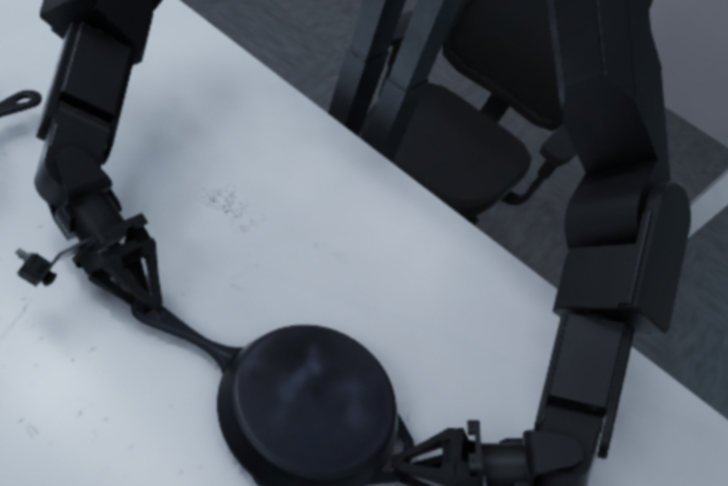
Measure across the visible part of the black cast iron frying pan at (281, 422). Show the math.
Real size ~ 19.0 cm
Opposite edges: (220, 424), (345, 334)
Apparent size = sqrt((345 - 220)**2 + (424 - 334)**2) = 154 px
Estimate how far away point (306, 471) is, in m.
0.562
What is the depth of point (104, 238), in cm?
58.7
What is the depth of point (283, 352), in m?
0.635
